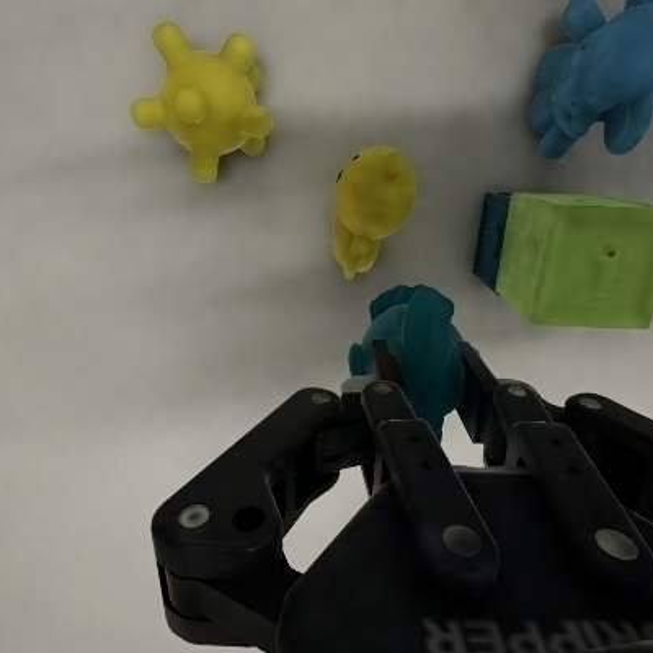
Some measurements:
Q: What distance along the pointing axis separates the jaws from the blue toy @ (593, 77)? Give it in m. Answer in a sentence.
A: The fingertips would draw level with the blue toy @ (593, 77) after a forward move of 0.062m.
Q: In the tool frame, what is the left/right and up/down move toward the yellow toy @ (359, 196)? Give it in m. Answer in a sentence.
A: In gripper coordinates, pointing the fingers straight at the yellow toy @ (359, 196) calls for a shift of 0.020m to the left and 0.057m up.
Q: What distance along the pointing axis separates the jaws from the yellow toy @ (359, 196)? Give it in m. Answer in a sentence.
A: The fingertips would draw level with the yellow toy @ (359, 196) after a forward move of 0.063m.
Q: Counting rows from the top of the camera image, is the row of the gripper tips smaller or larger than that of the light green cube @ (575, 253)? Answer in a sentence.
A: The row number is larger for the gripper tips.
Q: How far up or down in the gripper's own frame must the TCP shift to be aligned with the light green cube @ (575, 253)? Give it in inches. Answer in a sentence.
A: For the arm to point straight at the light green cube @ (575, 253), its up/down shift in the gripper's own frame is 1.4in up.
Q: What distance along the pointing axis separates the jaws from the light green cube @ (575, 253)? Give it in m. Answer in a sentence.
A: The fingertips would draw level with the light green cube @ (575, 253) after a forward move of 0.031m.
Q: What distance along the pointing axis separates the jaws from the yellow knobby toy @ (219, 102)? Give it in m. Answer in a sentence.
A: The fingertips would draw level with the yellow knobby toy @ (219, 102) after a forward move of 0.089m.
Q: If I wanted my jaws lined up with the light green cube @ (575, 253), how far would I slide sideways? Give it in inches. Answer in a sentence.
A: The arm's lateral step to align the jaws with the light green cube @ (575, 253) is 2.8in to the right.
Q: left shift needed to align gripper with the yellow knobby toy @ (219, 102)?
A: yep
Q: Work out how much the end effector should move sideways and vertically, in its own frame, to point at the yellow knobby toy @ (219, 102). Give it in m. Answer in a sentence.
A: To line the gripper up with the yellow knobby toy @ (219, 102) in its own frame, it should move 0.090m to the left and 0.100m up.
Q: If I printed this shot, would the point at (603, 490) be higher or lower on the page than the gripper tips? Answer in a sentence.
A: The point at (603, 490) is lower in the shot.
